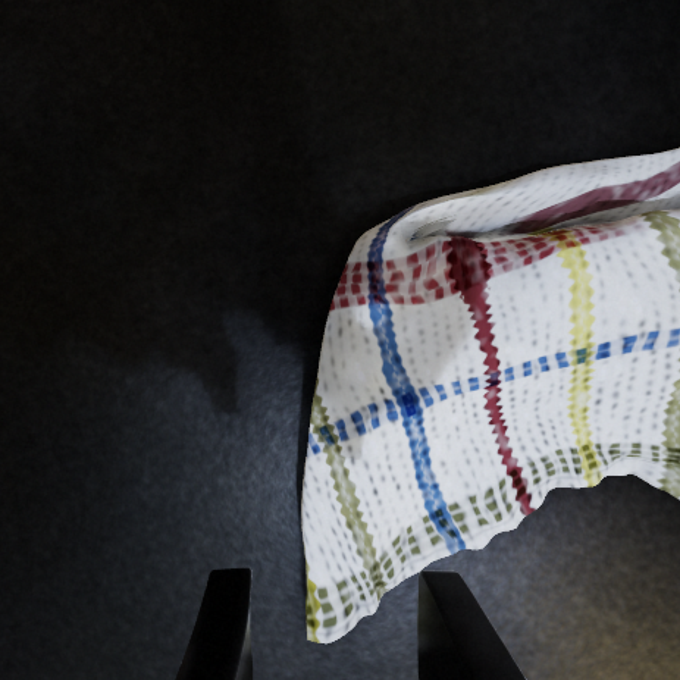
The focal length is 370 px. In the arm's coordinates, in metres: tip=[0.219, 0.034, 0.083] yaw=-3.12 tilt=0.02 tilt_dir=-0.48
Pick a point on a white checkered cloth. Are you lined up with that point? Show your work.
White checkered cloth: pixel (585, 381)
Spot straight below the gripper: (319, 490)
Offset right in the image: about 0.084 m
Offset up in the image: about 0.037 m
Image right, in the arm's axes = (cos(yaw), sin(yaw)) = (cos(-3.12), sin(-3.12)) = (-1.000, -0.022)
Image up, in the arm's axes = (-sin(yaw), cos(yaw)) = (0.022, -1.000)
Move = offset right * image right + offset up * image up = 0.084 * (-1.000, -0.022) + 0.037 * (0.022, -1.000) = (-0.083, -0.039) m
New position = tip + move = (0.219, 0.034) + (-0.083, -0.039) = (0.136, -0.005) m
Distance to move = sqrt((-0.083)^2 + (-0.039)^2) = 0.092 m
Lined up (within 0.02 m)? 0.092 >= 0.02, so no
